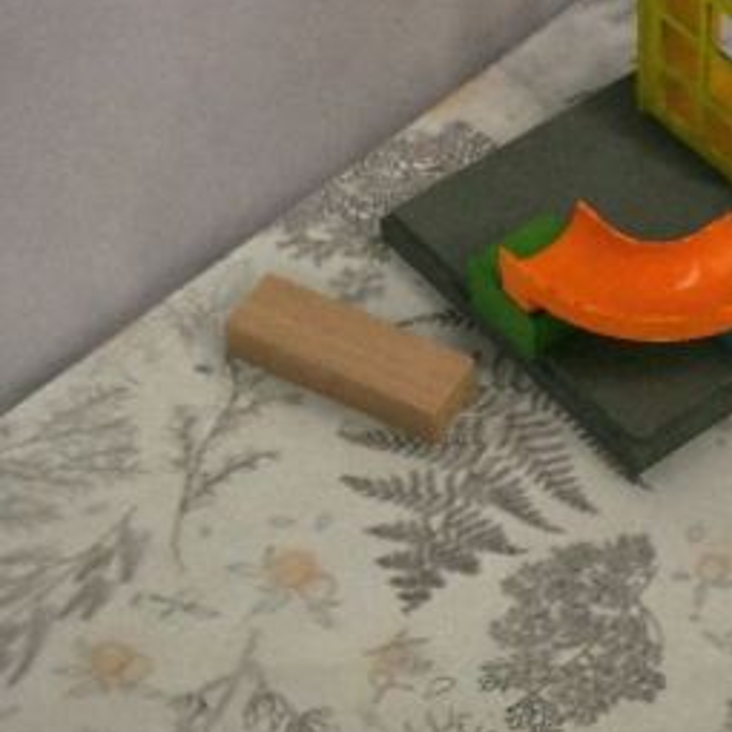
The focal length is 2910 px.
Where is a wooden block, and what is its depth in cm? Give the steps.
Location: (388, 380)
Opposite edges: (235, 307), (464, 405)
Apparent span = sqrt((464 - 235)^2 + (405 - 307)^2) = 249 px
Real span: about 7.8 cm
Distance = focal length * real span / apparent span = 2910 * 7.8 / 249 = 91.2 cm
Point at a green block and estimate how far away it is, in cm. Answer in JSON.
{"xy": [518, 322], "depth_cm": 88.2}
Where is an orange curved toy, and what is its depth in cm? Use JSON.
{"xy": [589, 262], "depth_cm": 87.9}
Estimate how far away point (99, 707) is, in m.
0.811
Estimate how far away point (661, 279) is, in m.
0.874
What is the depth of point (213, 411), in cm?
88.4
